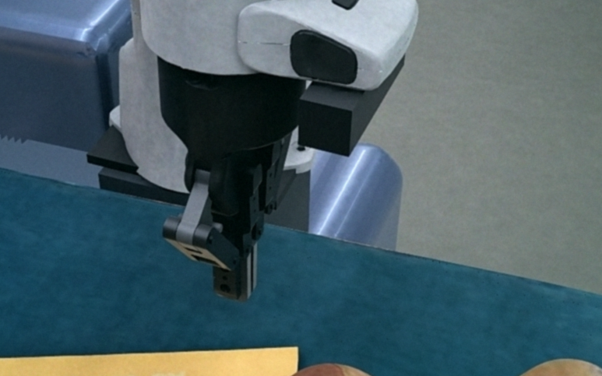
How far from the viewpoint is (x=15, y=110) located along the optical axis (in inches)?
41.48

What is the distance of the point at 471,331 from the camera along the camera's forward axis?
730 millimetres

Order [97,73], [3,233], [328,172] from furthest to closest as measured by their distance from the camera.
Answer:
[328,172]
[97,73]
[3,233]

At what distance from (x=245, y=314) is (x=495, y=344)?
17.7 cm

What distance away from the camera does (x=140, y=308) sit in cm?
74.1

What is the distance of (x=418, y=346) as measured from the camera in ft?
2.357

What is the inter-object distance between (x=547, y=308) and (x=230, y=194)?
12.36 inches

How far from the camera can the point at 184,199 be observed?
2.772ft

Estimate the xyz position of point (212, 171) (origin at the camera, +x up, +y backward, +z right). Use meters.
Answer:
(0.008, -0.516, -0.044)

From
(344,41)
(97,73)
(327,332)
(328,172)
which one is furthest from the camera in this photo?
(328,172)

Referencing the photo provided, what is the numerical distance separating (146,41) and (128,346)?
28.7cm

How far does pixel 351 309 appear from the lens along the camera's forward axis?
74.4 centimetres

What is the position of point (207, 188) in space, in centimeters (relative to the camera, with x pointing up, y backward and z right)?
(0.0, -52.2, -4.7)

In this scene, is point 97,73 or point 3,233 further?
point 97,73

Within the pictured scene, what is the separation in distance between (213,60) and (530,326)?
36.7 cm

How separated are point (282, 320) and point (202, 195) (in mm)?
234

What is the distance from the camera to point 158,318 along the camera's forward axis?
73.4 centimetres

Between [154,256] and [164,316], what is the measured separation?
0.208ft

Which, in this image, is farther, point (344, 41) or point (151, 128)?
point (151, 128)

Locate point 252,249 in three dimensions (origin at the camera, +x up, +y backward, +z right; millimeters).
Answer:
(-35, -593, -28)

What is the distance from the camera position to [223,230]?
596 mm

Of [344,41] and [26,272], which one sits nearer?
[344,41]

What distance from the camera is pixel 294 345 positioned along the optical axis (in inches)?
28.21
